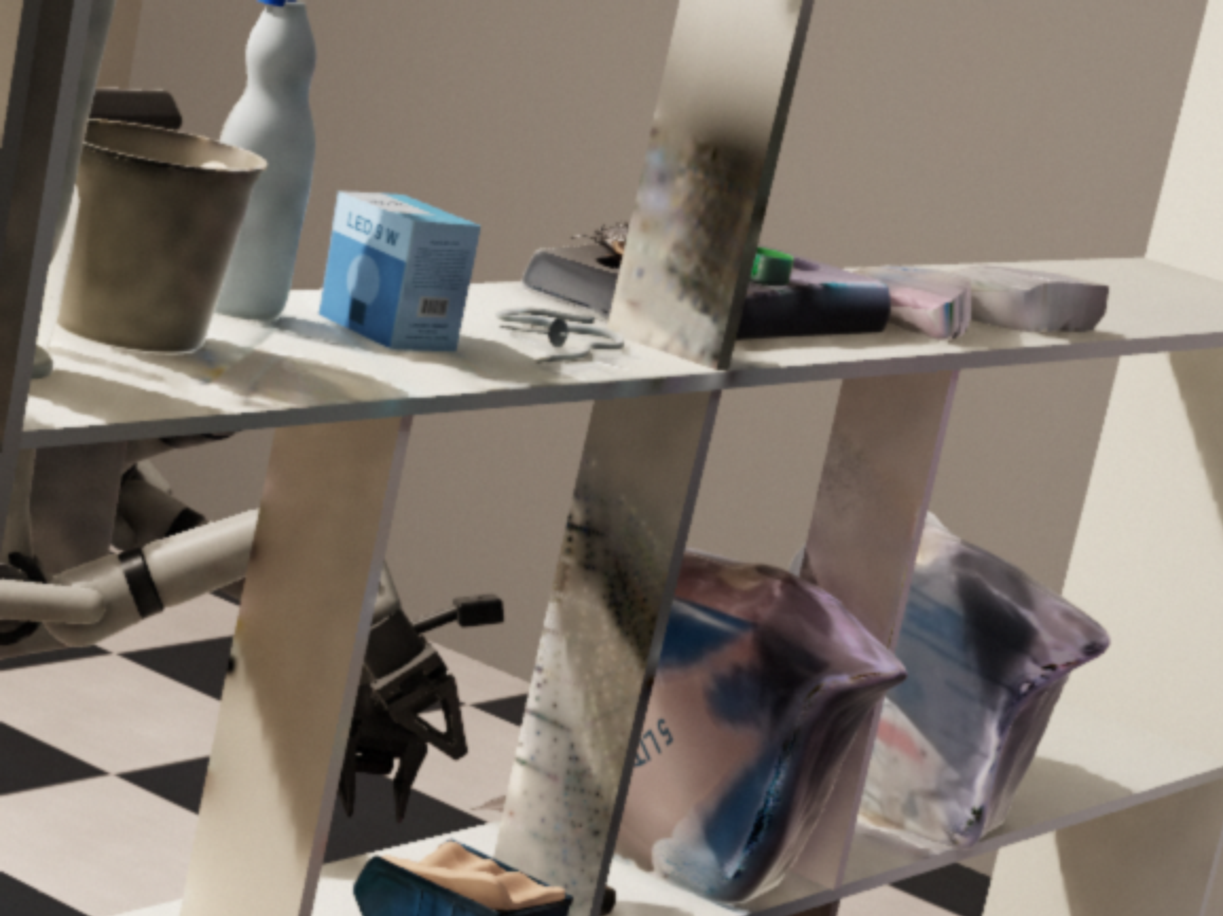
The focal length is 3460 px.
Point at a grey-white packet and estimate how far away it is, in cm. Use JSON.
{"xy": [1001, 303], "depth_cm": 348.9}
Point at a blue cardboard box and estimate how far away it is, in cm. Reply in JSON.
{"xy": [384, 284], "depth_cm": 280.1}
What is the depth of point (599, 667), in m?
3.09
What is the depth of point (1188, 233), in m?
4.17
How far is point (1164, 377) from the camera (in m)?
4.21
